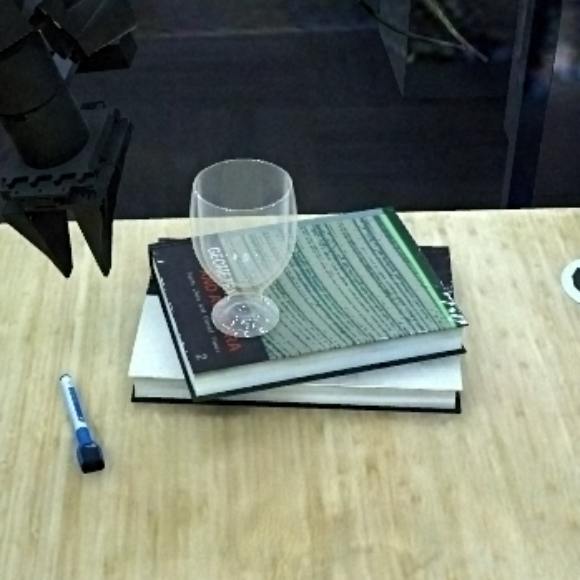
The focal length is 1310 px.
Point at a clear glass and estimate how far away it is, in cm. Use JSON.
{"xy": [248, 243], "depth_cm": 102.2}
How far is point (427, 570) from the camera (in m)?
0.968
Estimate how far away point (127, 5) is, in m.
0.947
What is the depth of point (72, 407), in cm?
110.8
